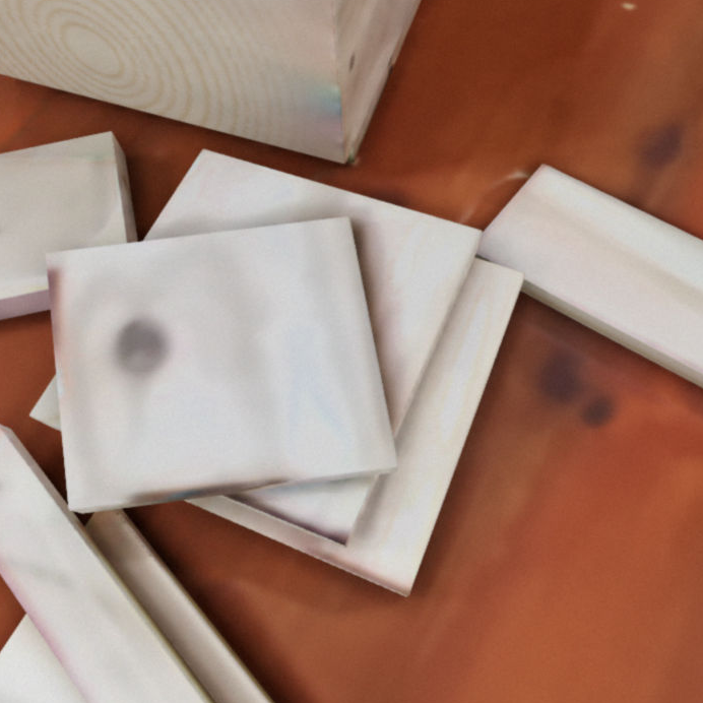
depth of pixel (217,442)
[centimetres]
17.5 cm.
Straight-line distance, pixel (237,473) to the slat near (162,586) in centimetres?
5.0 cm.
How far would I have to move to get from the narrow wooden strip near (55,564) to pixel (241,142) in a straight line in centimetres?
18.0 cm.
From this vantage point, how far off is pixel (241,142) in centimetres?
26.3 cm.
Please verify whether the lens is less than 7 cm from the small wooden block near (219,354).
No.
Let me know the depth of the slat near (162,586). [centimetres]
18.9 cm.
